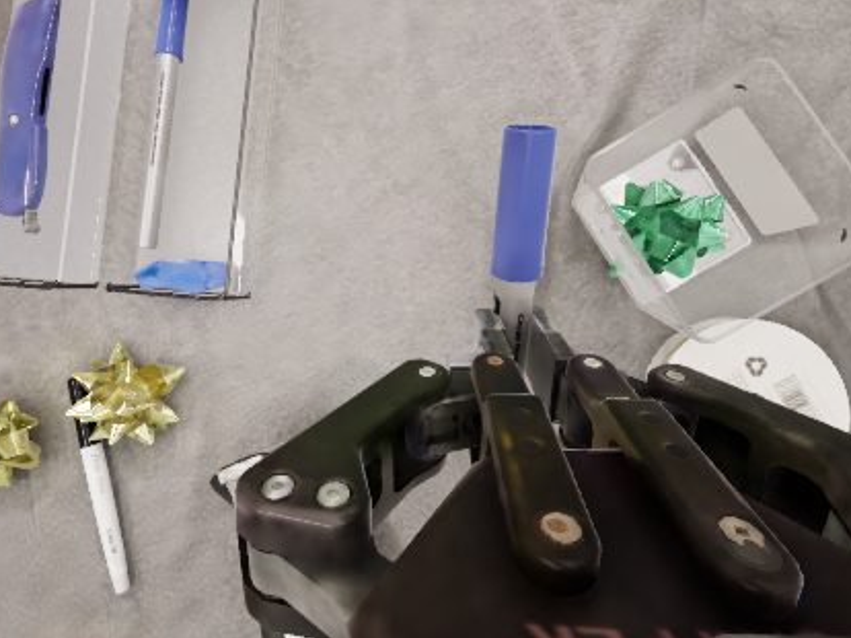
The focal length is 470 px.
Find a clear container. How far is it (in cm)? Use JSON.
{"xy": [763, 138], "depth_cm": 23.9}
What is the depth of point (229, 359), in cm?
31.3
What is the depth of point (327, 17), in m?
0.320
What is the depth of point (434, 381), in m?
0.114
